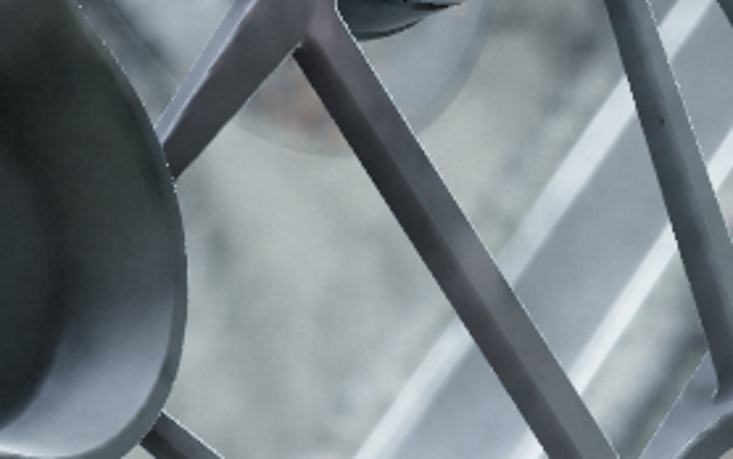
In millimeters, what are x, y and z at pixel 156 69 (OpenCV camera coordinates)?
(-42, -32, 1317)

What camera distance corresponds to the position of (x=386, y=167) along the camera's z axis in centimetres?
124.8

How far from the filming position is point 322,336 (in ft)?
4.39

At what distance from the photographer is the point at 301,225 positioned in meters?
1.34

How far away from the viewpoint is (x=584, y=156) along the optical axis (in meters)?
1.41

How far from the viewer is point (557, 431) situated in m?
1.27

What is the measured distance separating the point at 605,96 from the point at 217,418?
0.17m

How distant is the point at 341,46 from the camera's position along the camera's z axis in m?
1.25

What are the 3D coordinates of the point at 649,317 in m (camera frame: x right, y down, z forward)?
(0.059, 0.018, 1.367)

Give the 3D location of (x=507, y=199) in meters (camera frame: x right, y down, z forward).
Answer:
(0.030, -0.006, 1.397)

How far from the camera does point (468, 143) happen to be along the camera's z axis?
1.39m

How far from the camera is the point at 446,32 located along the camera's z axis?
1389 mm

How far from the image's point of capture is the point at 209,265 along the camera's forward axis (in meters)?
1.31
